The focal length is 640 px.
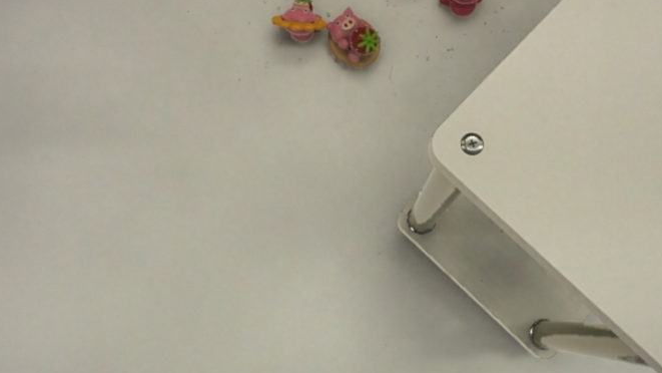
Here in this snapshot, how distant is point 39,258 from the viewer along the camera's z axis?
693mm

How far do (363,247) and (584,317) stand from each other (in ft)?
0.77

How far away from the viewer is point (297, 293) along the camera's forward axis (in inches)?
26.54

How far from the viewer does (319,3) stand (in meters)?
0.74

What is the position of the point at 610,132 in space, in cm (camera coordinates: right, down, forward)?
(15.5, -3.0, 34.0)

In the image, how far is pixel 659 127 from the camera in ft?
1.11

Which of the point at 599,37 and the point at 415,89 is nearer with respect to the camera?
the point at 599,37

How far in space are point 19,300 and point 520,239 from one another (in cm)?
55.3

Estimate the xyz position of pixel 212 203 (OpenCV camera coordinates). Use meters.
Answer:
(-0.125, 0.018, 0.697)

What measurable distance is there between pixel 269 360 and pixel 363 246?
0.495ft

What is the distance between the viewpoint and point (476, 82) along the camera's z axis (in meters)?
0.71

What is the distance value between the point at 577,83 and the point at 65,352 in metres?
0.57

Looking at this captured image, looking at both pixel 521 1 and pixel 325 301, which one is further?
pixel 521 1

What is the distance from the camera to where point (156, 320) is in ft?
2.21

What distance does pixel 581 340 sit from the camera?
1.498 ft

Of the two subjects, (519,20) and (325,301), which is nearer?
(325,301)

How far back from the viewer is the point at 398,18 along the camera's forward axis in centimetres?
73.0

